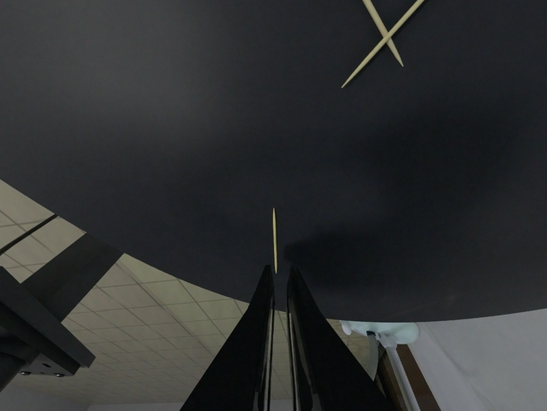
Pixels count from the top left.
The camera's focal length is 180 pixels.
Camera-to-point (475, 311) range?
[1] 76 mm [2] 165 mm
2
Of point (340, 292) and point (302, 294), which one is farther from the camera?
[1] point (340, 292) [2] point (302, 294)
1
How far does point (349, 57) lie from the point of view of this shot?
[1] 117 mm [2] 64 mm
2
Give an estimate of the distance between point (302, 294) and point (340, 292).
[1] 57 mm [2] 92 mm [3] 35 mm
2
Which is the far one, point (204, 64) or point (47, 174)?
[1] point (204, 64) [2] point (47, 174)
2
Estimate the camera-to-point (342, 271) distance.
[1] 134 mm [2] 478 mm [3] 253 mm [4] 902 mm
1
